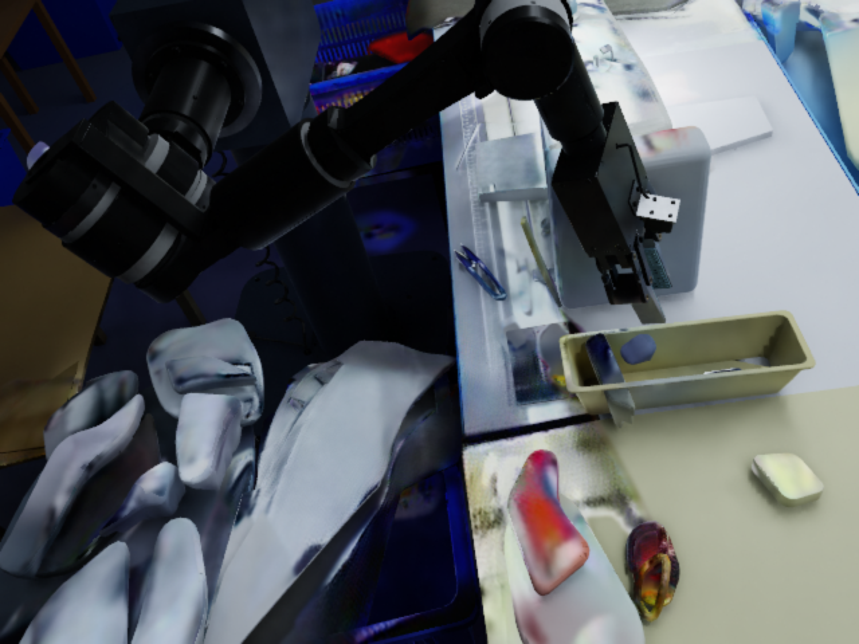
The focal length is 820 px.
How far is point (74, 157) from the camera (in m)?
0.644
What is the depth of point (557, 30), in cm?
50.8
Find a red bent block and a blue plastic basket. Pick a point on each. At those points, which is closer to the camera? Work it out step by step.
Red bent block: at (534, 515), depth ~ 80.0 cm
Blue plastic basket: at (350, 10), depth ~ 211.4 cm
Comparison: 80.0 < 211.4
Closer to the camera: red bent block
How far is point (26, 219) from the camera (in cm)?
192.3
